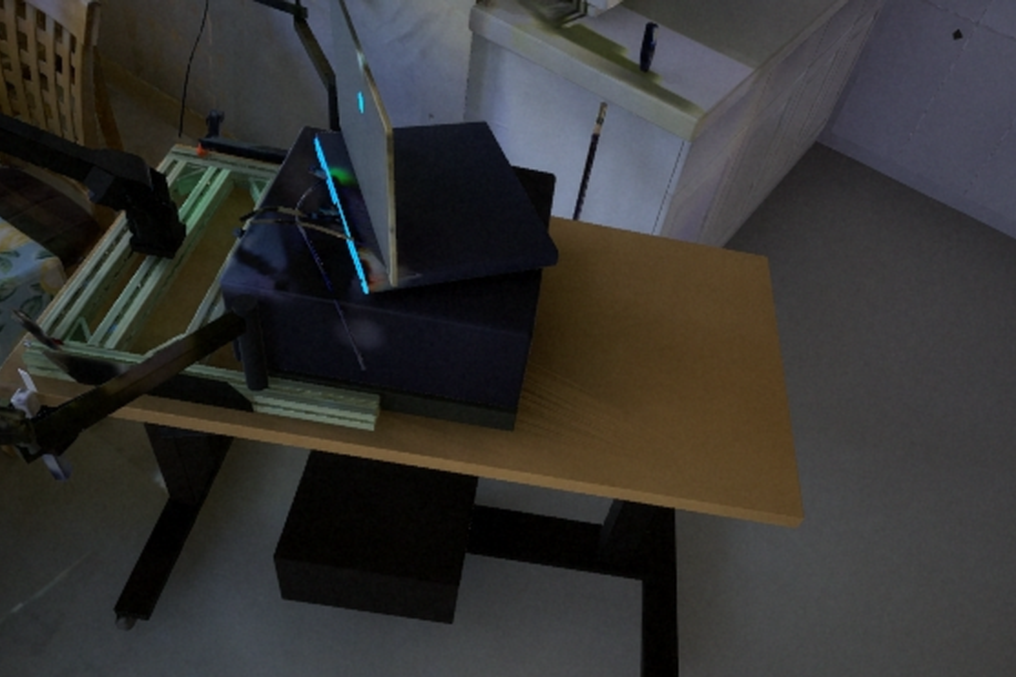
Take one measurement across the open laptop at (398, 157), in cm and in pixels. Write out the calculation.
Physical size ≈ 37.6 cm
Edge pixels: (332, 37), (466, 279)
Size in the image = √((466 - 332)² + (279 - 37)²) = 277 px
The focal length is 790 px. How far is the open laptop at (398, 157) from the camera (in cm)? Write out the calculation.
Distance from the camera = focal length × physical size / size in the image = 790 × 37.6 / 277 = 107.2 cm
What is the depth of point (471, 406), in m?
1.158
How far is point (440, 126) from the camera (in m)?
1.258
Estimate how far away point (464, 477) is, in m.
1.705
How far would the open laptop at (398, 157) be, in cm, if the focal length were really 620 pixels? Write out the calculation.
Distance from the camera = focal length × physical size / size in the image = 620 × 37.6 / 277 = 84.2 cm
